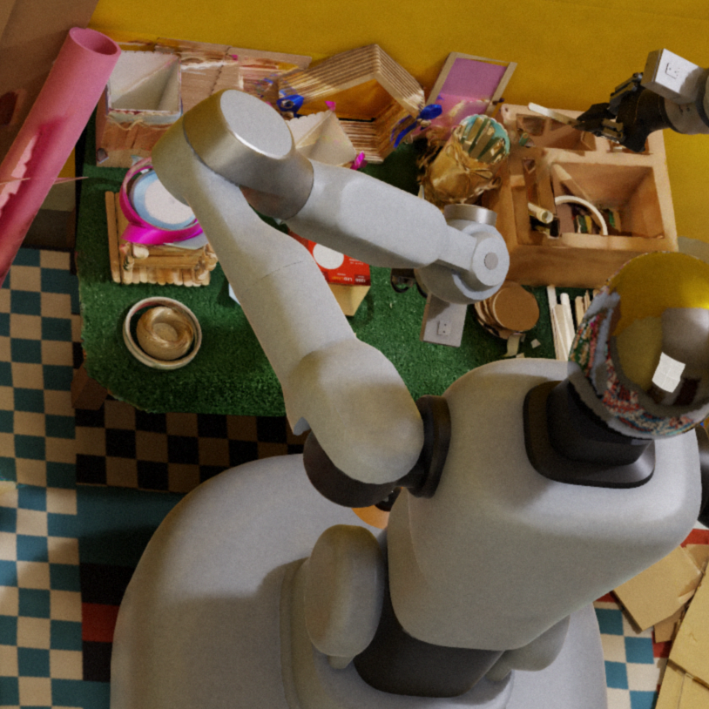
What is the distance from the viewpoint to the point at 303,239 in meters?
4.183

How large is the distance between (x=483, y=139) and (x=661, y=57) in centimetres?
34.0

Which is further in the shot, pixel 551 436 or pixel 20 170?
pixel 20 170

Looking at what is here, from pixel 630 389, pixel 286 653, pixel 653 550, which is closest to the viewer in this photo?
pixel 630 389

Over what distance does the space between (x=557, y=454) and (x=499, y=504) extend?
0.251 ft

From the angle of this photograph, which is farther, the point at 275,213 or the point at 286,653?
the point at 286,653

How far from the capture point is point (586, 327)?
3392 millimetres

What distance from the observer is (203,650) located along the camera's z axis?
4000 mm

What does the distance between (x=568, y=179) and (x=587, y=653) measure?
0.588 meters

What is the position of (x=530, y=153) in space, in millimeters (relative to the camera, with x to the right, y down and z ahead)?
(210, -240, 4284)

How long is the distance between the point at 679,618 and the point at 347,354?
3.675 ft

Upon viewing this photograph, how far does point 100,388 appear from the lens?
4.346 metres

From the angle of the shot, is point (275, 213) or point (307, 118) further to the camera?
point (307, 118)

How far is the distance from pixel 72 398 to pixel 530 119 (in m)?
0.655

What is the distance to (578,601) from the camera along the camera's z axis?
366.7cm

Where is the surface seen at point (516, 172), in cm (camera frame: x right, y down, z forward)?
(19.3, -21.7, 426.6)

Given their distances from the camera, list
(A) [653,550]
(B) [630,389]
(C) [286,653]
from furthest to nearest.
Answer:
(C) [286,653] > (A) [653,550] > (B) [630,389]

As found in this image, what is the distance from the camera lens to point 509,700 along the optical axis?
13.398ft

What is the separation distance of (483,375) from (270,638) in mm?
605

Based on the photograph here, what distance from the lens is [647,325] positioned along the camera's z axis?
3.300m

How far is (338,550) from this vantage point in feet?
12.653

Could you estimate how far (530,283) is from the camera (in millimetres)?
4320

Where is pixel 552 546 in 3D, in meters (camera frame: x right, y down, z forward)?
(0.194, 0.188, 3.516)
